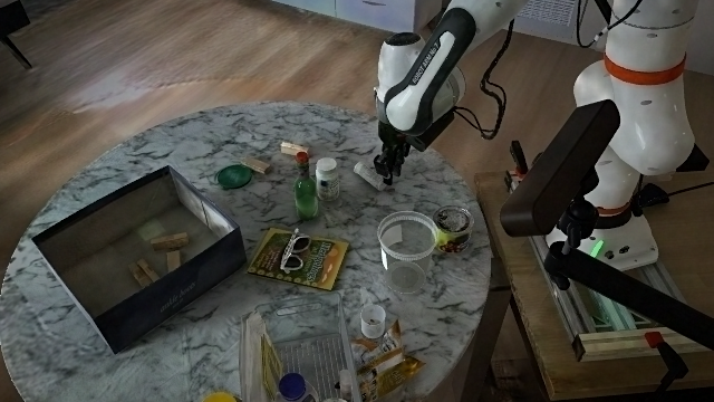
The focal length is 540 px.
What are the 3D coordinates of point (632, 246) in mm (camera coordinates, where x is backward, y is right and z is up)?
(-1100, 556, -91)

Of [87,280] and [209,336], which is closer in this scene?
[209,336]

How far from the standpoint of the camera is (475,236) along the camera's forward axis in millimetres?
1208

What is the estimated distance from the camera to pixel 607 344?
3.279 ft

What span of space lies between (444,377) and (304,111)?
2.875 feet

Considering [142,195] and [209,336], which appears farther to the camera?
[142,195]

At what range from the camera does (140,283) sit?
1112 millimetres

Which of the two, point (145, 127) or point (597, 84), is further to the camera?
point (145, 127)

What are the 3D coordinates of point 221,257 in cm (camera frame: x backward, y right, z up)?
(-108.1, -26.9, -11.2)

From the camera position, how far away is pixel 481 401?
1600 millimetres

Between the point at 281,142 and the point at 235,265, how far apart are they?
0.439m

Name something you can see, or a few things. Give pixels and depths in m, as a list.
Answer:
- large clear cup [398, 243]: 1.123 m
- green round lid [243, 173]: 1.360 m
- dark shoe box [94, 252]: 1.183 m
- hedgehog book [270, 254]: 1.166 m
- green sauce bottle [309, 189]: 1.180 m
- translucent measuring scoop [368, 332]: 1.011 m

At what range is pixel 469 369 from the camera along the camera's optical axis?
141.6cm

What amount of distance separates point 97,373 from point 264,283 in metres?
0.342

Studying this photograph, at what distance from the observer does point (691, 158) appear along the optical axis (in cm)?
138.1

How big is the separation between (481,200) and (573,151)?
0.920 meters

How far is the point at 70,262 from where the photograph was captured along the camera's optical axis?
3.788 ft

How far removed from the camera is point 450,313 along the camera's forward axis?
3.491 ft
